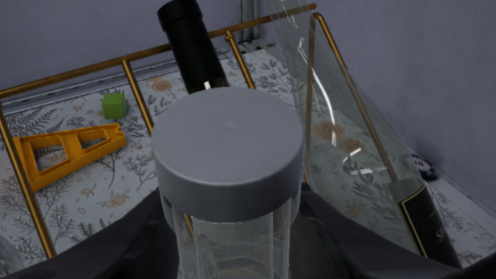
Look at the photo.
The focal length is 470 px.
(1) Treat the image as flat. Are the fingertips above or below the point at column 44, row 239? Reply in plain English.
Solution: The fingertips appear above the point at column 44, row 239 in the image.
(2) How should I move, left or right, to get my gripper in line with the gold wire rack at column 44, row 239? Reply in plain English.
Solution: To center on the gold wire rack at column 44, row 239, the arm must translate left.
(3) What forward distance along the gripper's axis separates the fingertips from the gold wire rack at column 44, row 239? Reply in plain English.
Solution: Along where the gripper points, the separation between its tips and the gold wire rack at column 44, row 239 is 55 mm.
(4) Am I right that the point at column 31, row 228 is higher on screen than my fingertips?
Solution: No.
